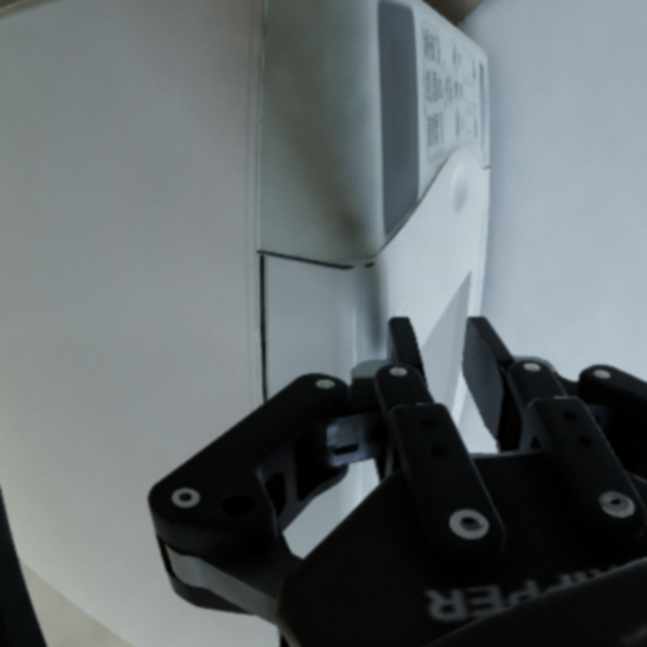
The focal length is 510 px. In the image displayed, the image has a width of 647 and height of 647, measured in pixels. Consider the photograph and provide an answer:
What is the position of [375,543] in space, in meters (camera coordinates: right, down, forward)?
(0.008, 0.036, 0.077)

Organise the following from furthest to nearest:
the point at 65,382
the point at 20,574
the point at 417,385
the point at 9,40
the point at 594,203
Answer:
1. the point at 594,203
2. the point at 65,382
3. the point at 9,40
4. the point at 417,385
5. the point at 20,574

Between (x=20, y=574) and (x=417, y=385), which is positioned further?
(x=417, y=385)

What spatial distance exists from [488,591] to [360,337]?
0.10 metres

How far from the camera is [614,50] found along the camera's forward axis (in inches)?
12.43

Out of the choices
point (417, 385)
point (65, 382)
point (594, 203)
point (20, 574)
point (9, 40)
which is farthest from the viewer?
point (594, 203)

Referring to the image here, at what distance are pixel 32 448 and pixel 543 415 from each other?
0.34 metres

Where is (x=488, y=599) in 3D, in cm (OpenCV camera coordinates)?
(2.3, 4.1, 6.4)

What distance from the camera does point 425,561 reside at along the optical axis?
2.84 inches

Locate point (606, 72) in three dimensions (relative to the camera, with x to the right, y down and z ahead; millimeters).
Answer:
(225, -196, 326)

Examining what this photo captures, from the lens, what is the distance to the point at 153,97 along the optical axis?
0.525ft

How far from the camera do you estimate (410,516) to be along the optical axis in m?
0.08

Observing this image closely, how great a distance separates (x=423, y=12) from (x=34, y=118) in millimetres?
182

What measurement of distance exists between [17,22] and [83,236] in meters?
0.11

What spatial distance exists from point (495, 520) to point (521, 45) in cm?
39.9

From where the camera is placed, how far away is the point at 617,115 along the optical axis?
1.101 ft

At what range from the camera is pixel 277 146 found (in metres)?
0.15

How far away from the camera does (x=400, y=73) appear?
0.536 ft

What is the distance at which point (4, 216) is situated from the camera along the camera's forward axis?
230 millimetres

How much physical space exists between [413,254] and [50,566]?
465mm

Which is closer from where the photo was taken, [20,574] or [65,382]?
[20,574]

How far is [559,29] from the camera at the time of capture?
329mm
